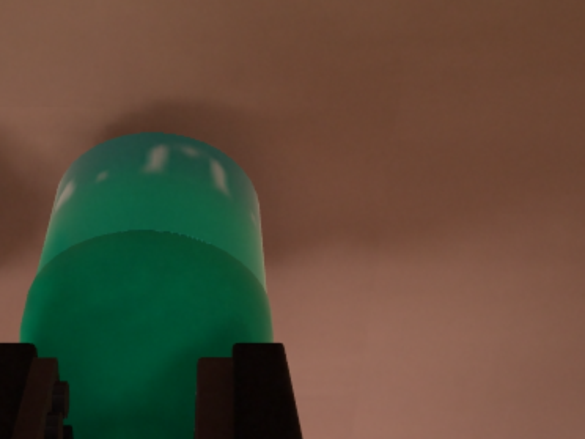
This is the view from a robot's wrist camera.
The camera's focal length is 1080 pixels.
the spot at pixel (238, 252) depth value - 4.3 inches
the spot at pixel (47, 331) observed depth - 3.9 inches
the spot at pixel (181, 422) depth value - 3.8 inches
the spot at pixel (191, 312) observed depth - 3.9 inches
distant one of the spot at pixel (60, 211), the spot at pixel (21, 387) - The spot at pixel (60, 211)
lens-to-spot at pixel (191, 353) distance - 3.8 inches
